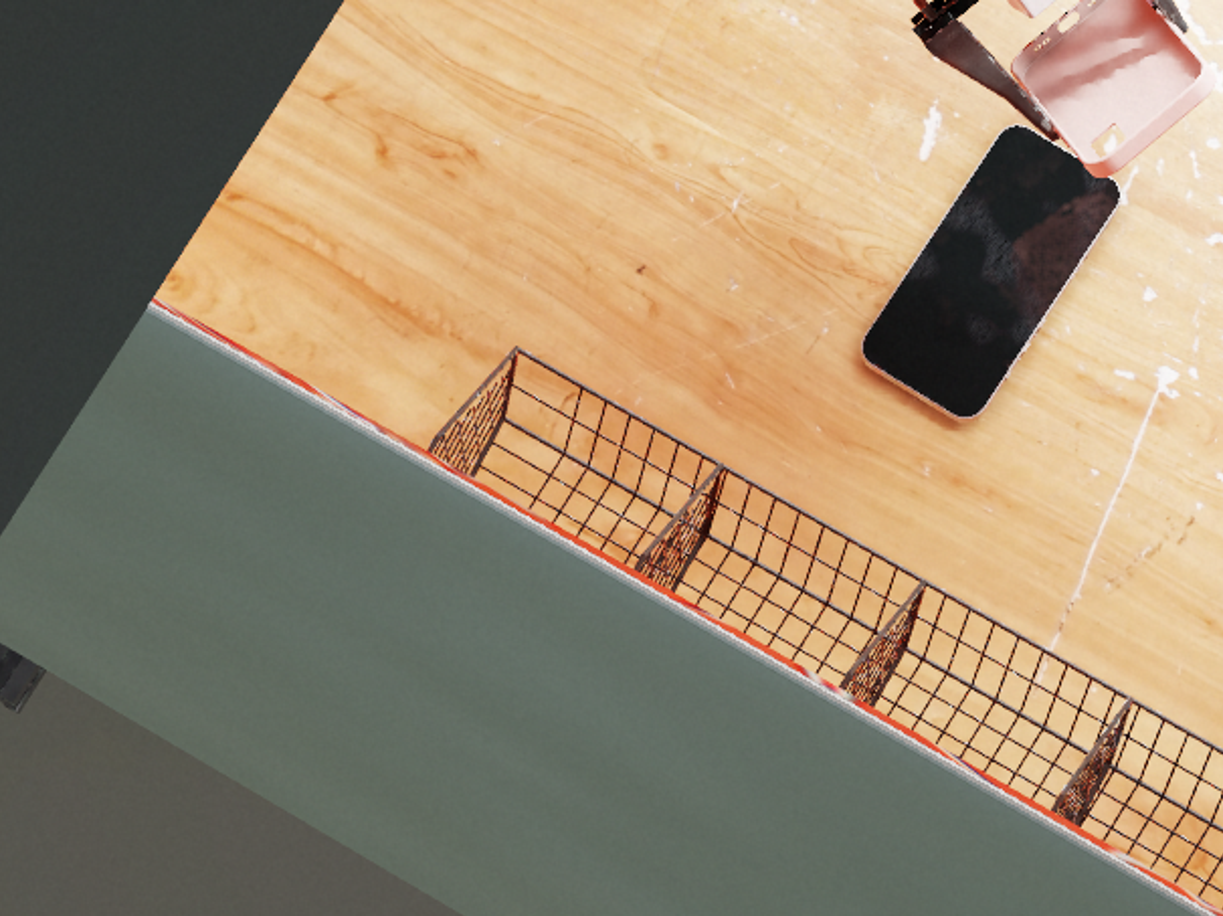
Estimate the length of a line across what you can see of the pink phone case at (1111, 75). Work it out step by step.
True size ≈ 7.7 cm
Endpoints: (1052, 125), (1173, 24)
Apparent size = sqrt((1173 - 1052)^2 + (125 - 24)^2) = 158 px
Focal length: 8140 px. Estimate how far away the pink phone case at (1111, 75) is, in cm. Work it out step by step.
Depth = focal length * true size / apparent size = 8140 * 7.7 / 158 = 396.7 cm
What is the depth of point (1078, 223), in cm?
410.4
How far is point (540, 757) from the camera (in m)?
3.567
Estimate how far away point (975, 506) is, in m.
4.080
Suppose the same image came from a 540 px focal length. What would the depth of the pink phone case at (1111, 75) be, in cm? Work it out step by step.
Depth = focal length * true size / apparent size = 540 * 7.7 / 158 = 26.3 cm
